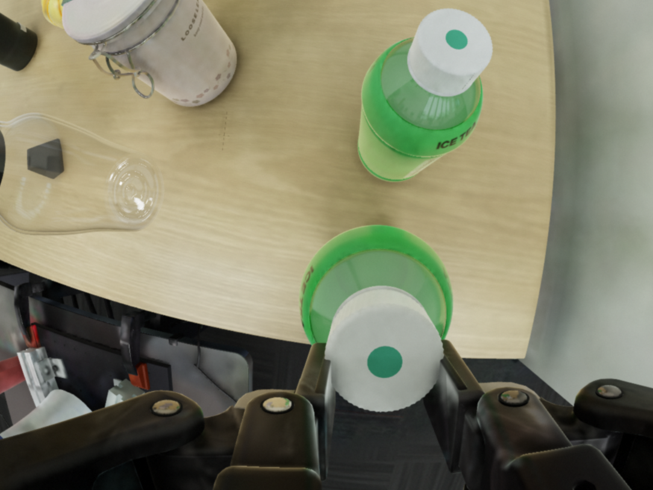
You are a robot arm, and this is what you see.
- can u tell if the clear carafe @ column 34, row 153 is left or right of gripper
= left
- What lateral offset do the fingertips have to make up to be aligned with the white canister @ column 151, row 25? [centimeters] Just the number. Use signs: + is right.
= -14.1
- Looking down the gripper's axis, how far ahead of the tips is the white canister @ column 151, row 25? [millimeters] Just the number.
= 81
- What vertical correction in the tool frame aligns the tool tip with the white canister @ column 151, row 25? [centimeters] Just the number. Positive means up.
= 17.3
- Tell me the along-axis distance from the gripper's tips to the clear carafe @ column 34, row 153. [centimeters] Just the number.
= 5.2
